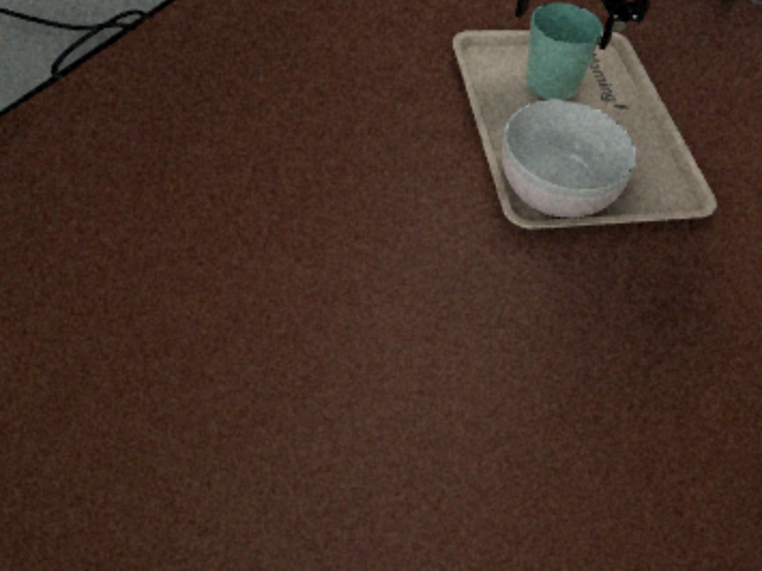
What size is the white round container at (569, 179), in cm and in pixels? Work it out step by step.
Actual span ≈ 12.3 cm
Edges: (502, 158), (634, 158)
Span in pixels = 634 − 502 = 132 px
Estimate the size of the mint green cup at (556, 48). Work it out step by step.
Actual span ≈ 10.0 cm
Edges: (538, 94), (575, 5)
Span in pixels = √((575 − 538)² + (94 − 5)²) = 96 px
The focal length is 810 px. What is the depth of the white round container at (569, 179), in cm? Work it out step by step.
Depth = focal length × actual span / span in pixels = 810 × 12.3 / 132 = 75.5 cm
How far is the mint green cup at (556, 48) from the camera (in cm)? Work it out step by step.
Depth = focal length × actual span / span in pixels = 810 × 10.0 / 96 = 84.4 cm
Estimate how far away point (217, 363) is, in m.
0.597
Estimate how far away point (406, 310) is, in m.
0.656
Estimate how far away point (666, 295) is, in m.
0.707
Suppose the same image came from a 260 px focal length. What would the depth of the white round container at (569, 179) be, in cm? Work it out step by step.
Depth = focal length × actual span / span in pixels = 260 × 12.3 / 132 = 24.2 cm
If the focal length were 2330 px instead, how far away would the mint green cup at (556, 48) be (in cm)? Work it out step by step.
Depth = focal length × actual span / span in pixels = 2330 × 10.0 / 96 = 242.7 cm
